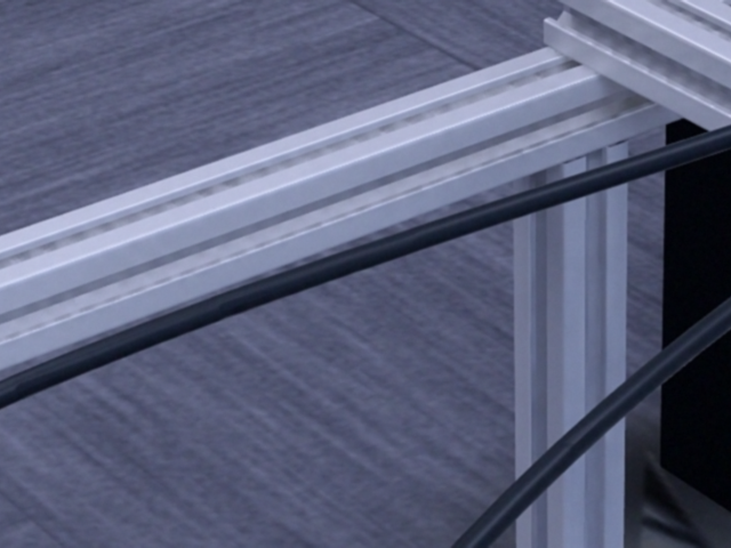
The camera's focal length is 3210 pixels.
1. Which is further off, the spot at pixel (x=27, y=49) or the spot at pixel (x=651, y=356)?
the spot at pixel (x=27, y=49)
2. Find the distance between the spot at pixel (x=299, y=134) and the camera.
0.72 m
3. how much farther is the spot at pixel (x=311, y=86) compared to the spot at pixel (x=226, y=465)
0.40 m
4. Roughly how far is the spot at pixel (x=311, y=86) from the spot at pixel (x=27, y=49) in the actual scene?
0.20 m
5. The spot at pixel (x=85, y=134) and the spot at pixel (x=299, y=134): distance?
1.32 m
